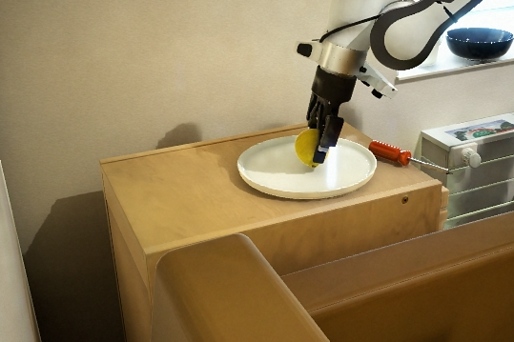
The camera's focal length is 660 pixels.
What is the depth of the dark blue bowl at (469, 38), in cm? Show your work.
Physical size: about 17.2 cm
Opposite edges: (446, 43), (512, 43)
Size in pixels = 512 - 446 = 66 px
Distance = focal length * physical size / size in pixels = 660 * 17.2 / 66 = 172.0 cm
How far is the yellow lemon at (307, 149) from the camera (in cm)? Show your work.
Physical size: about 6.8 cm
Opposite edges: (306, 129), (308, 165)
Size in pixels = sqrt((308 - 306)^2 + (165 - 129)^2) = 36 px
Distance = focal length * physical size / size in pixels = 660 * 6.8 / 36 = 124.7 cm
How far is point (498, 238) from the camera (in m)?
1.09
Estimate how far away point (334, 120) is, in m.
1.15
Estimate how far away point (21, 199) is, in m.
1.38
